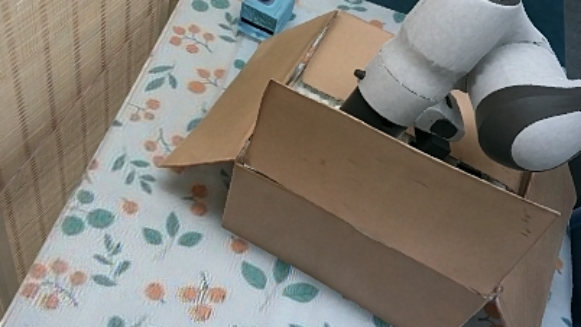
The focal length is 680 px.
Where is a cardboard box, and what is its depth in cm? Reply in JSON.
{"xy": [447, 266], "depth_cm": 74.7}
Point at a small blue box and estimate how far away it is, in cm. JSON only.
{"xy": [262, 23], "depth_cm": 117.1}
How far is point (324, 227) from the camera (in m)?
0.825
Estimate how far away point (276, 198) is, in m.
0.835
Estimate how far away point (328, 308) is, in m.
0.901
